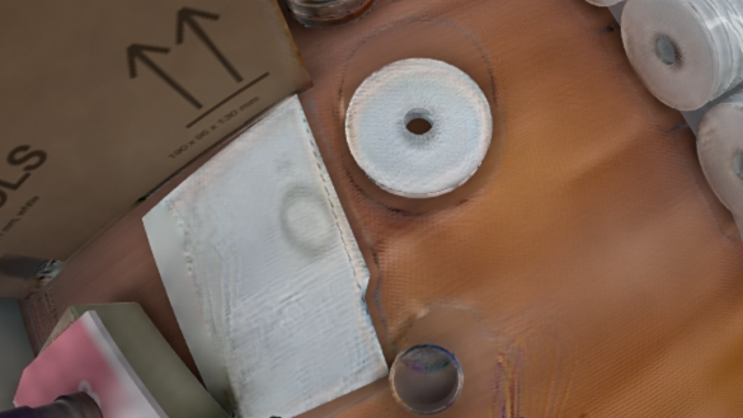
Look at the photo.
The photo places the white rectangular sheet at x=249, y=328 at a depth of 17.0 cm.
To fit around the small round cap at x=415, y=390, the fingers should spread 2.7 cm.
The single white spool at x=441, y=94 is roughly 5.6 cm across.
